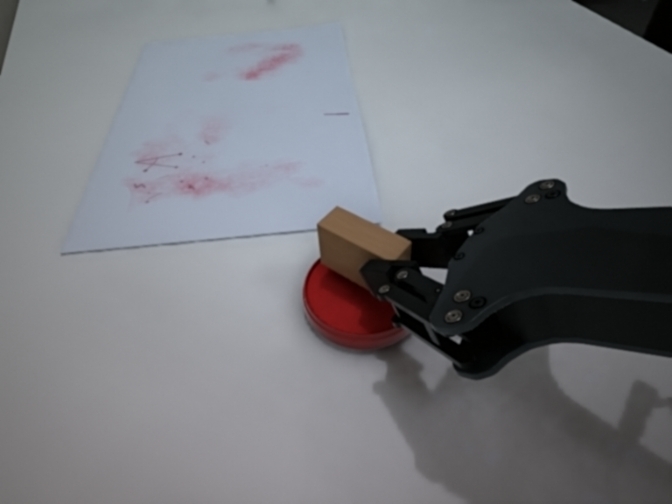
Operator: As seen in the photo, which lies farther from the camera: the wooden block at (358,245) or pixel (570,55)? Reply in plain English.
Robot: Pixel (570,55).
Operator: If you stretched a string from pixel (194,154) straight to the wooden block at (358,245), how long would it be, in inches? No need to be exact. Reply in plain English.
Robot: Close to 8 in.
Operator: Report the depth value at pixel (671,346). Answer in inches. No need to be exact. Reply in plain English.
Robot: I'd say 5 in.
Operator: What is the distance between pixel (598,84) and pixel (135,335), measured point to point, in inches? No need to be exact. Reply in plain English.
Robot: roughly 16 in
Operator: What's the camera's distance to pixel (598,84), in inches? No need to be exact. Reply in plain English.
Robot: It's about 16 in away.
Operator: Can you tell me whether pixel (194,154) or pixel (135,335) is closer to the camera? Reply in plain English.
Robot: Pixel (135,335) is closer to the camera.
